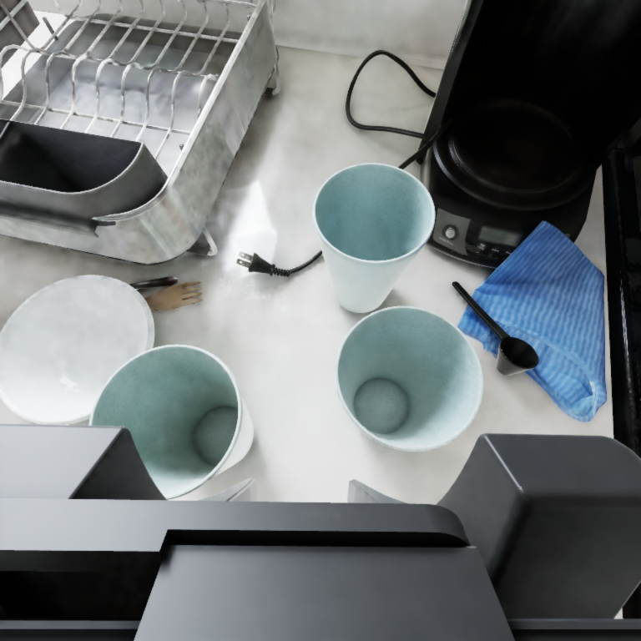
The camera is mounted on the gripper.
Taking the cutlery caddy at (94, 166) as the closer one, how much farther is the point at (510, 218)? Answer in cm. Leave out the unit. 5.8
How far back from the lens is the silver dish rack at (189, 90)? Answer in cm. Leave out the unit. 48.3
how far between the black power cord at (264, 266) and the cutlery caddy at (94, 166)
Answer in cm. Leave out the unit. 16.4
For this image, determine the depth of the point at (288, 335). Answer in cm. Leave out the unit. 37.1
